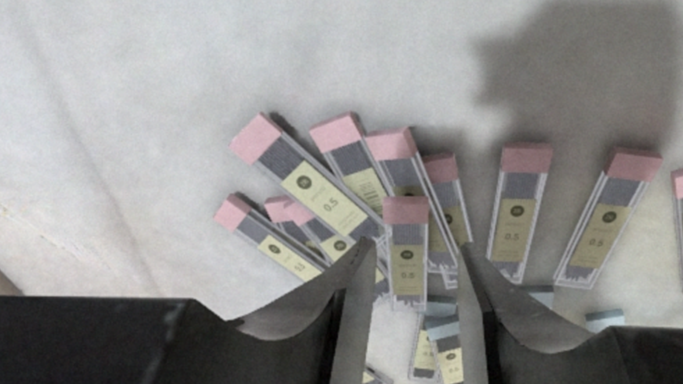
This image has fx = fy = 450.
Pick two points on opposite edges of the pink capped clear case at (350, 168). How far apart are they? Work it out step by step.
Physical size ≈ 1.8 cm
Edge pixels: (336, 176), (374, 157)
Apparent size = √((374 - 336)² + (176 - 157)²) = 42 px
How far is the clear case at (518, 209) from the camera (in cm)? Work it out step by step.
Physical size ≈ 1.9 cm
Edge pixels: (494, 204), (538, 214)
Apparent size = √((538 - 494)² + (214 - 204)²) = 45 px
Depth = focal length · physical size / apparent size = 450 · 1.9 / 45 = 19.0 cm
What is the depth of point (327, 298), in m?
0.096
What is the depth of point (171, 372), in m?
0.036
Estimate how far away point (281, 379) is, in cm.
6.5
